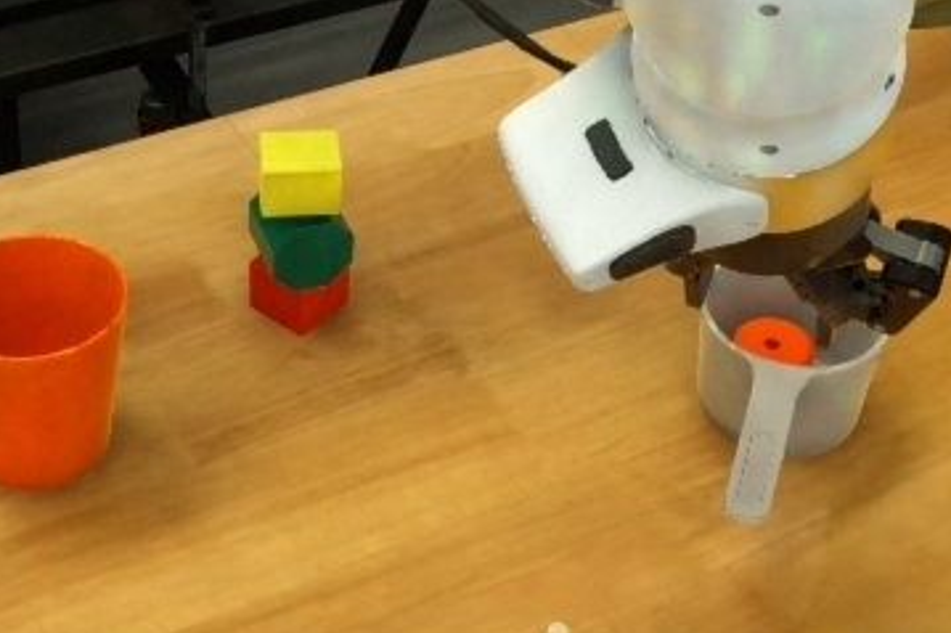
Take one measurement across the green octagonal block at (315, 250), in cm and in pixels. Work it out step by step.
Actual size ≈ 4.6 cm
Opposite edges: (252, 237), (352, 259)
Size in the image = √((352 - 252)² + (259 - 237)²) = 102 px
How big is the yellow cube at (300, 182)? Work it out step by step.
Actual size ≈ 3.6 cm
Opposite edges: (300, 132), (300, 214)
Size in the image = 214 - 132 = 82 px
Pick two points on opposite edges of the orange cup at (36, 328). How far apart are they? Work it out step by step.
Actual size ≈ 10.4 cm
Opposite edges: (11, 236), (77, 478)
Size in the image = √((77 - 11)² + (478 - 236)²) = 251 px
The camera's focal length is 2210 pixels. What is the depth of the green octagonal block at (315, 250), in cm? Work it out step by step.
Depth = focal length · actual size / size in the image = 2210 · 4.6 / 102 = 99.7 cm
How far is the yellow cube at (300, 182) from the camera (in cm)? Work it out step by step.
Depth = focal length · actual size / size in the image = 2210 · 3.6 / 82 = 97.0 cm
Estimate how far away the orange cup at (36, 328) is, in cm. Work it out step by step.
Depth = focal length · actual size / size in the image = 2210 · 10.4 / 251 = 91.6 cm
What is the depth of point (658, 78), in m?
0.681
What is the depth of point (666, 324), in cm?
105.4
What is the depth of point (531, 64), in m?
1.215
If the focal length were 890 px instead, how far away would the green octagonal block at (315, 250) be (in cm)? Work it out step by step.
Depth = focal length · actual size / size in the image = 890 · 4.6 / 102 = 40.1 cm
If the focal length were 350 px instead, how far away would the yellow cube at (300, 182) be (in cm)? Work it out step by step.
Depth = focal length · actual size / size in the image = 350 · 3.6 / 82 = 15.4 cm
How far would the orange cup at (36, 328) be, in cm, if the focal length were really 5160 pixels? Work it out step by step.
Depth = focal length · actual size / size in the image = 5160 · 10.4 / 251 = 213.8 cm
